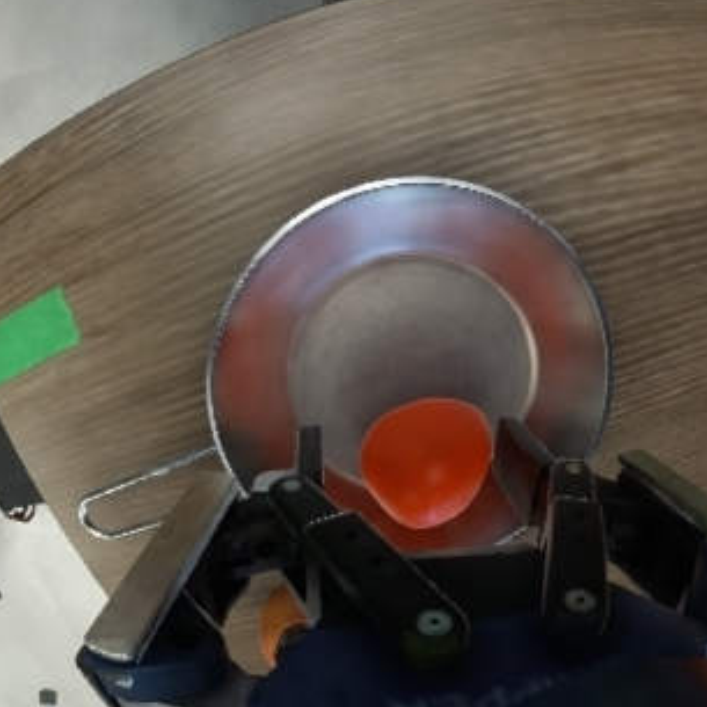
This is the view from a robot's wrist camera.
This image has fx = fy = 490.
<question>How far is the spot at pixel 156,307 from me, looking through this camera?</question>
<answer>164 mm.</answer>
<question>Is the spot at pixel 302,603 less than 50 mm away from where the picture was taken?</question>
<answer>No.</answer>
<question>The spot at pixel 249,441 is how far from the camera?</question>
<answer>159 mm.</answer>
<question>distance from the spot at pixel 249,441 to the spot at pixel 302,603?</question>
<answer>67 mm.</answer>
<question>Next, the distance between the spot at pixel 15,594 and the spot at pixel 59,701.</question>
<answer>561 mm.</answer>
